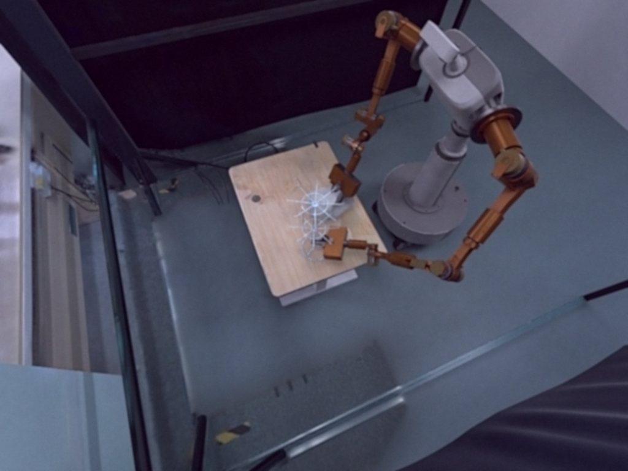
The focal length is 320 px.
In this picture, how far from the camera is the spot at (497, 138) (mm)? 1039 mm
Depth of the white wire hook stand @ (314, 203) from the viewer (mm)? 1219 mm
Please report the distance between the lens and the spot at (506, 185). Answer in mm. 1007 mm
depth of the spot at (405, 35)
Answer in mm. 1290 mm
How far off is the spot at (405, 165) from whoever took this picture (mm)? 2093 mm
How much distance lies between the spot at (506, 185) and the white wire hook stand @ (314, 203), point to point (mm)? 646 mm
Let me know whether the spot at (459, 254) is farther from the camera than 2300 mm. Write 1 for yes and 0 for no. 0
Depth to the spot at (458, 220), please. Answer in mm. 1914 mm
